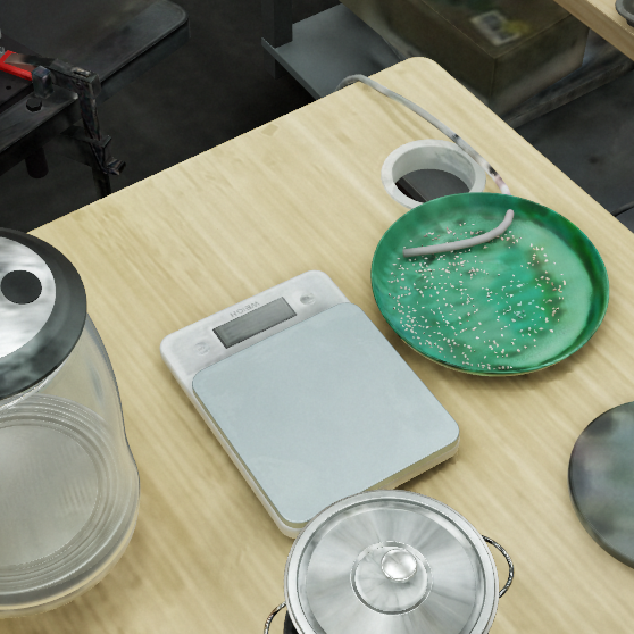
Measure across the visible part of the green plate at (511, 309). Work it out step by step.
True size ≈ 19.0 cm
Opposite edges: (371, 284), (608, 284)
Size in the image = 608 - 371 = 237 px
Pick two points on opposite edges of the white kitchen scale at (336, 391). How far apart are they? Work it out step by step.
True size ≈ 15.1 cm
Opposite edges: (227, 453), (388, 341)
Size in the image = sqrt((388 - 227)^2 + (453 - 341)^2) = 196 px
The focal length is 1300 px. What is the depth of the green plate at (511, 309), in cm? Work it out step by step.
Distance = focal length * true size / size in the image = 1300 * 19.0 / 237 = 104.2 cm
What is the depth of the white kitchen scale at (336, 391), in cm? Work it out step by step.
Distance = focal length * true size / size in the image = 1300 * 15.1 / 196 = 100.2 cm
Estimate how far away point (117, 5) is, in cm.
134.1
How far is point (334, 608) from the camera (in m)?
0.736
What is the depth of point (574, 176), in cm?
209.9
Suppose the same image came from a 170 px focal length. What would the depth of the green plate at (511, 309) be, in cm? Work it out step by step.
Distance = focal length * true size / size in the image = 170 * 19.0 / 237 = 13.6 cm
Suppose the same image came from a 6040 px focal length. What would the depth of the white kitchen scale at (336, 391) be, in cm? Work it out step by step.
Distance = focal length * true size / size in the image = 6040 * 15.1 / 196 = 465.3 cm
